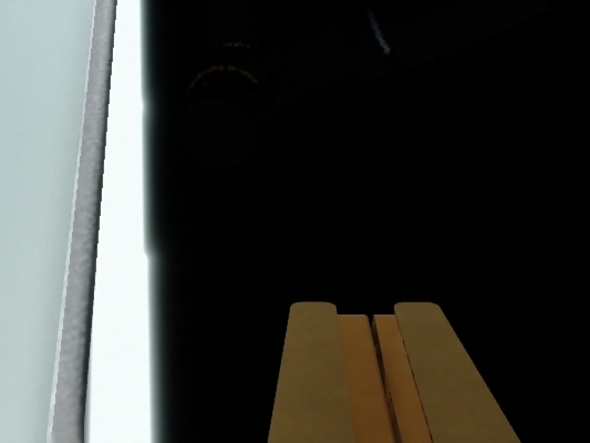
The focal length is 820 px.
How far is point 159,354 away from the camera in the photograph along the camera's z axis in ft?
0.317

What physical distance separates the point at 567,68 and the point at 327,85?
37mm

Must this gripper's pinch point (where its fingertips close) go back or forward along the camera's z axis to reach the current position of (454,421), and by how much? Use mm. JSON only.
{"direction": "back", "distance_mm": 20}

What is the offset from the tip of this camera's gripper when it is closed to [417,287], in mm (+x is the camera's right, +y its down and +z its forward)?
(9, -6, 22)

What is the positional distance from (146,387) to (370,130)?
49 mm

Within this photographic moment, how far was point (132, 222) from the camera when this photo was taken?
0.354ft

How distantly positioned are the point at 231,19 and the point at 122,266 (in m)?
0.049

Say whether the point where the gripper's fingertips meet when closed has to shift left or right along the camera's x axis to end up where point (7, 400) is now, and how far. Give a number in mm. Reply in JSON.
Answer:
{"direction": "left", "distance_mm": 42}

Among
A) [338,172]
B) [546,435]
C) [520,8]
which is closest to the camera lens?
[546,435]

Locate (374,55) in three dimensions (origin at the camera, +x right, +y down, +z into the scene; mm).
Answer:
(12, -26, 128)

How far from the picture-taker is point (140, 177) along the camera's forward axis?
11.2cm

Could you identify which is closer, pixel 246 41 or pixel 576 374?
pixel 576 374

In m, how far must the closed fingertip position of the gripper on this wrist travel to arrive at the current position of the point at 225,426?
0.020

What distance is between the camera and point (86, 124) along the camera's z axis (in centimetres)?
11.9

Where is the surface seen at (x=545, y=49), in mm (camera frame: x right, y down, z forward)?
(39, -27, 130)

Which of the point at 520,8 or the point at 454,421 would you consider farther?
the point at 520,8

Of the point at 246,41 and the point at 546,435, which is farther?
the point at 246,41

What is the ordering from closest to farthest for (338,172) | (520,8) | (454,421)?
(454,421)
(338,172)
(520,8)

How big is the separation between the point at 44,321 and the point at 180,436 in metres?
0.028

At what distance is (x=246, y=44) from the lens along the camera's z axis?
129 millimetres

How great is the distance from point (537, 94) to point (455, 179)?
22 millimetres

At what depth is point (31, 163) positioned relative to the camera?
0.123m

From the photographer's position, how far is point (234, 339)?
9.8cm

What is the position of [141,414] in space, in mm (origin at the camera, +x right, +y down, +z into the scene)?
(-17, 22, 92)

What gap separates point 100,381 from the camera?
0.310 ft

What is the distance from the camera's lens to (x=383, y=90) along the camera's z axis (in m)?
0.124

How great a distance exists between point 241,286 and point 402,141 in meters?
0.033
